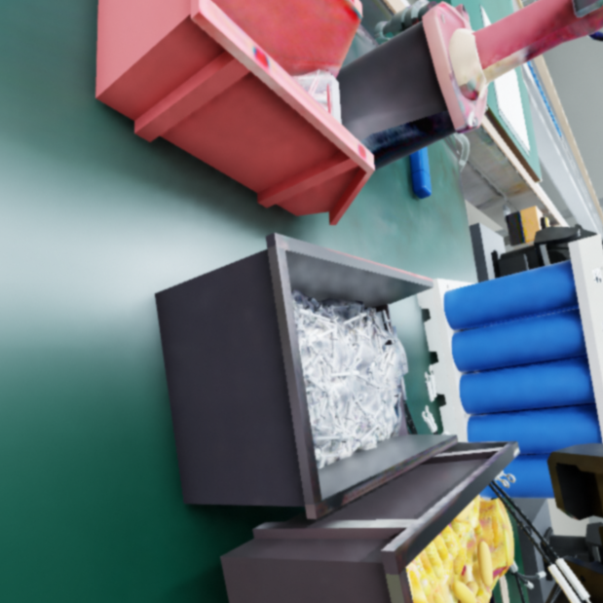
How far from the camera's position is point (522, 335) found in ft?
1.30

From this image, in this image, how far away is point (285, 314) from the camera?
16.6 centimetres

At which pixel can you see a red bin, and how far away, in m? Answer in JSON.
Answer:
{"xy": [211, 57], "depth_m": 0.204}

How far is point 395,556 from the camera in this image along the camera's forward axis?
11.5cm

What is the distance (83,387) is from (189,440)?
0.155 ft

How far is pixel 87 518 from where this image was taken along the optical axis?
16.8 cm

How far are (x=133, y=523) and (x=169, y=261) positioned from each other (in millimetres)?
118

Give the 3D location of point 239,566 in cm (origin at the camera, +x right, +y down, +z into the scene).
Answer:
(-2.2, 9.4, 15.4)

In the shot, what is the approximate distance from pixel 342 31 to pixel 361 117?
0.245ft

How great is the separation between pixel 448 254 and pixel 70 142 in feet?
1.45

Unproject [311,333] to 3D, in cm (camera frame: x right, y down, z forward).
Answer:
(0.6, 1.8, 23.7)

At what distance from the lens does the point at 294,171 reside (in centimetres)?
27.6

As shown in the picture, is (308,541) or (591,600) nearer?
(308,541)

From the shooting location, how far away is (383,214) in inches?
17.07

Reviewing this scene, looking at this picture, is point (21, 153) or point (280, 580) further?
point (21, 153)

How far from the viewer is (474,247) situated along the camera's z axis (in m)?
0.71

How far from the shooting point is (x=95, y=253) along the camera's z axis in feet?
0.67

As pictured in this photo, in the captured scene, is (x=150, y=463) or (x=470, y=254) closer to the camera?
(x=150, y=463)
